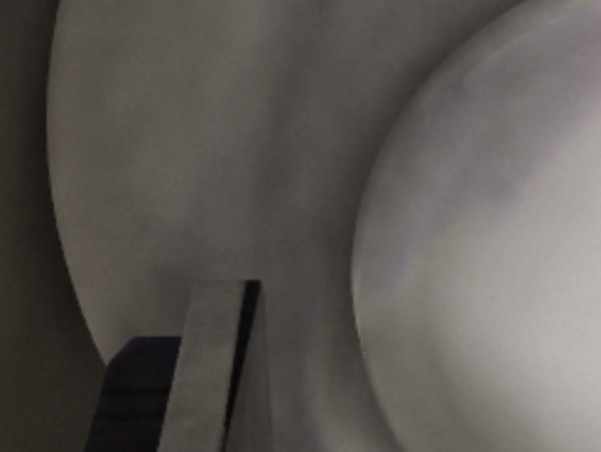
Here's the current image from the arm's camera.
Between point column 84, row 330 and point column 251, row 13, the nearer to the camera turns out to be point column 251, row 13.
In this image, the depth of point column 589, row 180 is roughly 7 in.
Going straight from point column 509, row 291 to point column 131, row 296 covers 2 in.
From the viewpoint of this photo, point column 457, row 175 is 7 in away.
